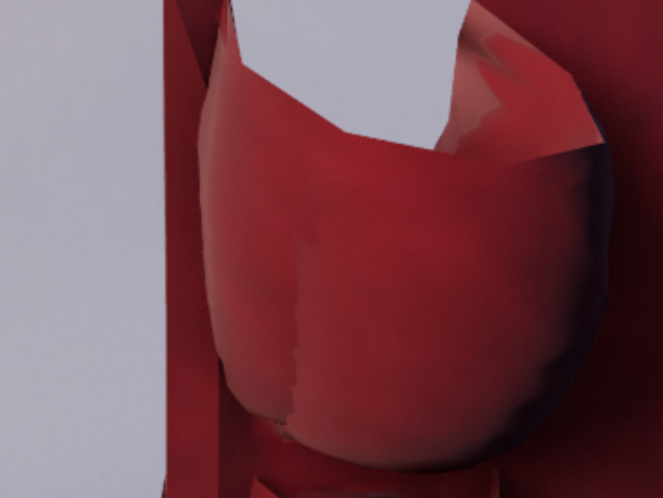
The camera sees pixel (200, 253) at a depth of 8.1cm.
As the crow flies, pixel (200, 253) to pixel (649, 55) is 2.2cm.
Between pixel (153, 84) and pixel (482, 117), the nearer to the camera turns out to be pixel (482, 117).
